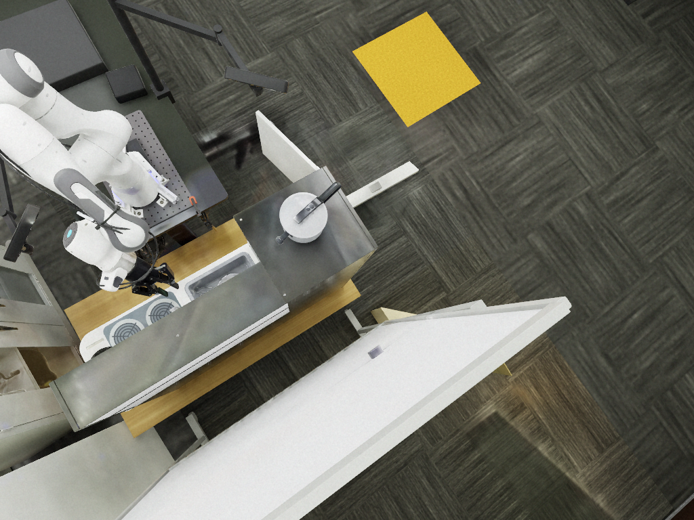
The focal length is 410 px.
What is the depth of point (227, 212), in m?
2.340
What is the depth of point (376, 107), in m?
2.582
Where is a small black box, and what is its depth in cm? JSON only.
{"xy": [129, 87], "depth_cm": 163.4}
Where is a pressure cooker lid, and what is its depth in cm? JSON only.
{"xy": [294, 210], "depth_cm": 109.4}
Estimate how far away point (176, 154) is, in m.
1.658
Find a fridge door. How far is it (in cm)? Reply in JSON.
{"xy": [274, 139], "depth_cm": 131.0}
